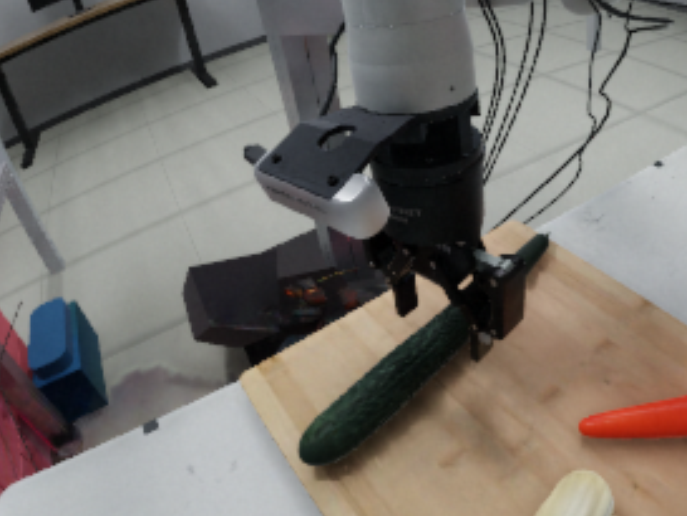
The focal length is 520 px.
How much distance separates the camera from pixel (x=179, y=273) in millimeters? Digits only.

1624

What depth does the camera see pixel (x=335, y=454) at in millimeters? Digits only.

366

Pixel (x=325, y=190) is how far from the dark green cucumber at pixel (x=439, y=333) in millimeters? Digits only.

212

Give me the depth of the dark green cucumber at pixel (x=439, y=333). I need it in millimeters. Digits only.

419

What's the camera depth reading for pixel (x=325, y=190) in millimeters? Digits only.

250

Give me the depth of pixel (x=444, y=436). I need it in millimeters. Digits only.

385

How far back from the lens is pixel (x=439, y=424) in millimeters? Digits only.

395

